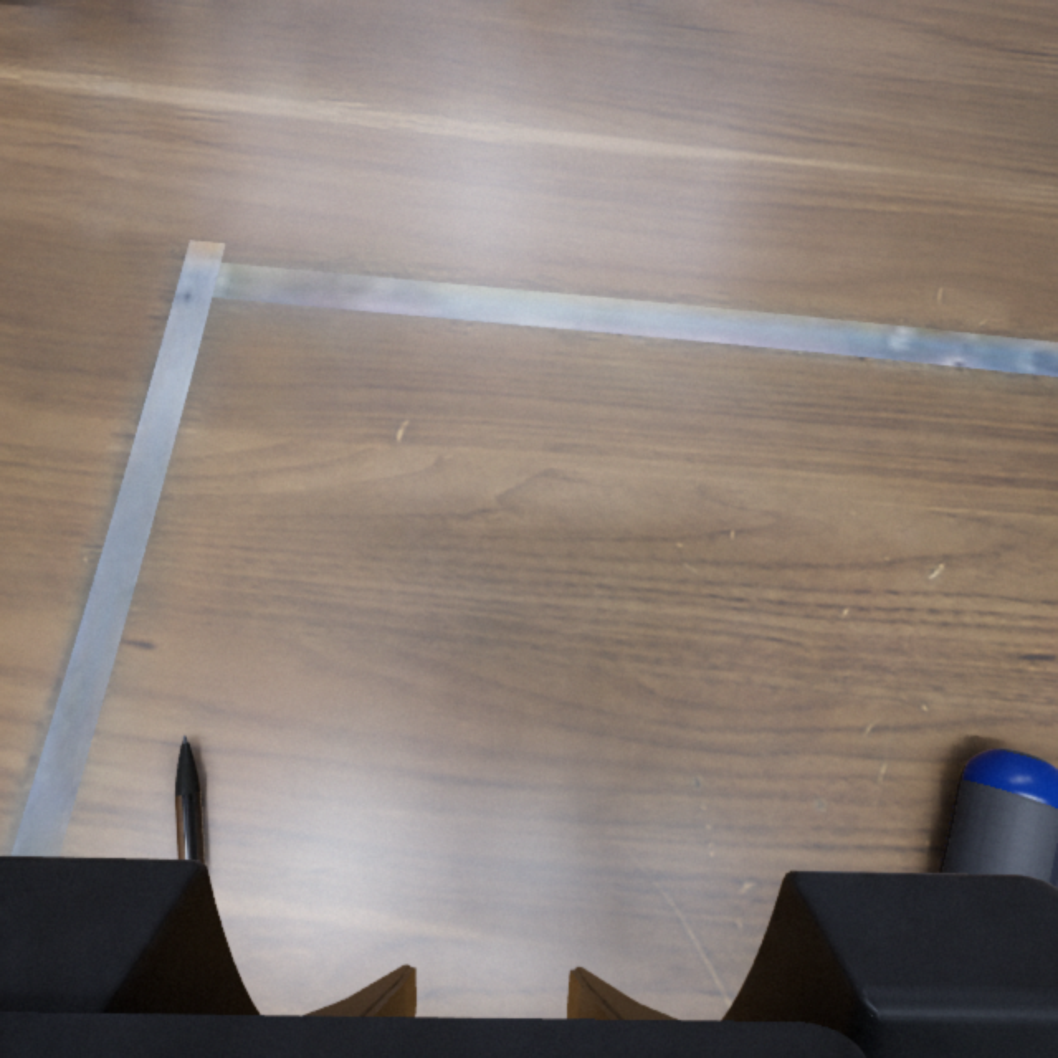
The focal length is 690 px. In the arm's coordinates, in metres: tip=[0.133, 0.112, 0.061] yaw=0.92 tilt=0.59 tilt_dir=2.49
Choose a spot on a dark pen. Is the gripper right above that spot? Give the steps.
Dark pen: pixel (190, 786)
Going straight down, the gripper lands at: (495, 880)
Gap right in the image ~ -0.106 m
Gap up in the image ~ 0.029 m
Image right, in the arm's axes = (cos(yaw), sin(yaw)) = (cos(0.92), sin(0.92)) = (0.606, 0.796)
Image up, in the arm's axes = (-sin(yaw), cos(yaw)) = (-0.796, 0.606)
Move = gap right * image right + gap up * image up = -0.106 * (0.606, 0.796) + 0.029 * (-0.796, 0.606) = (-0.087, -0.067) m
Goal = tip + move = (0.133, 0.112) + (-0.087, -0.067) = (0.046, 0.045) m
Length of the move = sqrt((-0.087)**2 + (-0.067)**2) = 0.110 m
Lined up (within 0.02 m)? 0.110 >= 0.02, so no
